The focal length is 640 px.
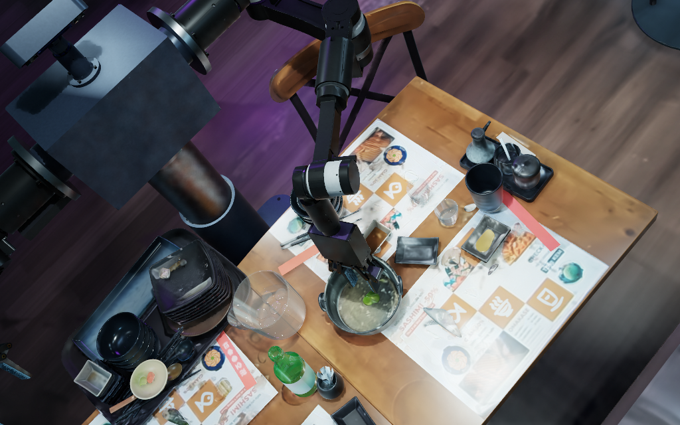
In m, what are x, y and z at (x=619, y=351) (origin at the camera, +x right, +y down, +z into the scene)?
(0.864, 0.429, 1.968)

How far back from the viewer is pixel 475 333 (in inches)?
52.67

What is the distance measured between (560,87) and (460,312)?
4.726ft

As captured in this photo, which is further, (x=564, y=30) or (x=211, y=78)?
(x=211, y=78)

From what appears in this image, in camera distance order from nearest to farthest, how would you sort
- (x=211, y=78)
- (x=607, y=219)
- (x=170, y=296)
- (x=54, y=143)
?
1. (x=54, y=143)
2. (x=607, y=219)
3. (x=170, y=296)
4. (x=211, y=78)

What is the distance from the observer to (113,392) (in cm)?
147.9

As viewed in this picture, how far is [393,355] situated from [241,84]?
1.94 m

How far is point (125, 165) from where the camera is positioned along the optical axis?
1.28 metres

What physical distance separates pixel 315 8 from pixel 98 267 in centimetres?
182.4

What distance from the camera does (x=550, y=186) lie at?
4.740 feet

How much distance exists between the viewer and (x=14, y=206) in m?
1.20

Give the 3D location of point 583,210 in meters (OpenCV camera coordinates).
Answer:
(0.533, -0.004, 1.396)

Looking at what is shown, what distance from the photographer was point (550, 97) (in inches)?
97.23

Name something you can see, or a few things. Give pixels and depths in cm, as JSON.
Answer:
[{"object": "black square plate", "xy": [178, 289], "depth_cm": 149.5}, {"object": "stacked black bowl", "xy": [115, 337], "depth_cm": 149.7}, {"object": "white sauce dish", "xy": [95, 383], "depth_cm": 147.2}, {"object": "black rectangular dish", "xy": [422, 252], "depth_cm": 144.8}, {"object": "clear container", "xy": [275, 299], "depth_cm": 146.3}, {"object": "chair", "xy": [394, 22], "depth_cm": 172.7}]

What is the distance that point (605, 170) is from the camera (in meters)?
2.26

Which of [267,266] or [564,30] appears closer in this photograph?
[267,266]

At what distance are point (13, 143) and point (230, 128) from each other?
1.72 m

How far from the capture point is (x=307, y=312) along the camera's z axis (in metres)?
1.49
